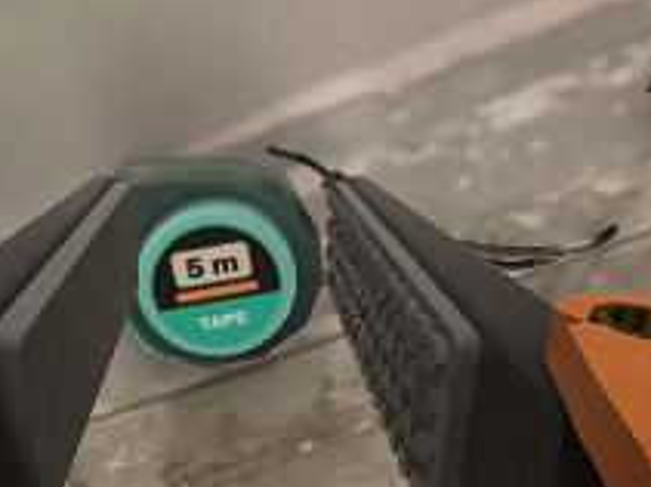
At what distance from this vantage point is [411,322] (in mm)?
61

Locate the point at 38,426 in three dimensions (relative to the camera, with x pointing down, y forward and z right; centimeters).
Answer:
(1.6, 5.0, -2.6)

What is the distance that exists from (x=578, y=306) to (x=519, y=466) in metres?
0.01

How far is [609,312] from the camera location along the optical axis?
0.146 ft

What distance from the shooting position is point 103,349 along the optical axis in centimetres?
7.7

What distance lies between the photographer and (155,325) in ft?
0.57

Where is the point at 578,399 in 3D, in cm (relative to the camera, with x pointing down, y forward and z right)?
(0.9, 3.8, 1.4)

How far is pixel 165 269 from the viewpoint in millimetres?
169

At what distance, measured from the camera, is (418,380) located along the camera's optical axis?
0.193ft

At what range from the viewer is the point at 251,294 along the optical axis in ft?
0.57

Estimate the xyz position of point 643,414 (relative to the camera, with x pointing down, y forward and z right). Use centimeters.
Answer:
(0.8, 3.2, 1.5)

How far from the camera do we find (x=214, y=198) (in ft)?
0.55

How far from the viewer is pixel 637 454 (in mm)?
30
